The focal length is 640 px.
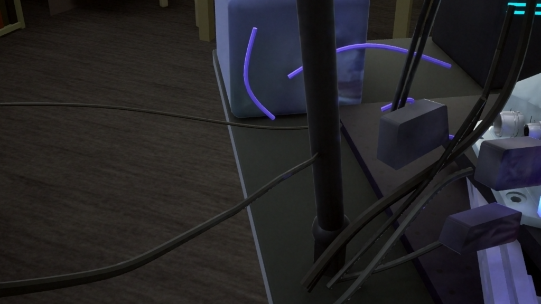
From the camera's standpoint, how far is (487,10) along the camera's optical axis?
2.693ft

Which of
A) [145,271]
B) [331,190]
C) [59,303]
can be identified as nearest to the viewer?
[331,190]

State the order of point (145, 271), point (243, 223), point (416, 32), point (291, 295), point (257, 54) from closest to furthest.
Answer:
point (416, 32), point (291, 295), point (257, 54), point (145, 271), point (243, 223)

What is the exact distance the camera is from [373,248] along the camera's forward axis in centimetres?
57.2

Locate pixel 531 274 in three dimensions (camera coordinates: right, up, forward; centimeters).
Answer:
(21.3, -10.0, 52.5)

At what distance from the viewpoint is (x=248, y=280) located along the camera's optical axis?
1617mm

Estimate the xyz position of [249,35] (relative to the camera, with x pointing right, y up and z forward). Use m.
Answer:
(-0.023, 0.131, 0.722)

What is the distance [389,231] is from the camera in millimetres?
593

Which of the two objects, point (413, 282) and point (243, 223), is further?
point (243, 223)

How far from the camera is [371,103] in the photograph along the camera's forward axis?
79.1 cm

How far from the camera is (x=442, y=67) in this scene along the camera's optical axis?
3.023ft

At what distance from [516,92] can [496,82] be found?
29.4 centimetres

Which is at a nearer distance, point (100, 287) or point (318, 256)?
point (318, 256)

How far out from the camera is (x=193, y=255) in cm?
169.9

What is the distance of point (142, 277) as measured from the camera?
1626 millimetres

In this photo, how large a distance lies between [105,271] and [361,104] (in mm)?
619

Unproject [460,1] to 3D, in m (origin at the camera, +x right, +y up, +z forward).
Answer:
(0.265, 0.210, 0.895)

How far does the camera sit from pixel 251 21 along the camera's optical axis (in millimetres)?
714

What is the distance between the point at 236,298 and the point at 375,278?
1068 mm

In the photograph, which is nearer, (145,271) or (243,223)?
(145,271)

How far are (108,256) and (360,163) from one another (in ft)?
3.820

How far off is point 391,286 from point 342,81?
311mm

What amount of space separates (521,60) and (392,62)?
0.445m
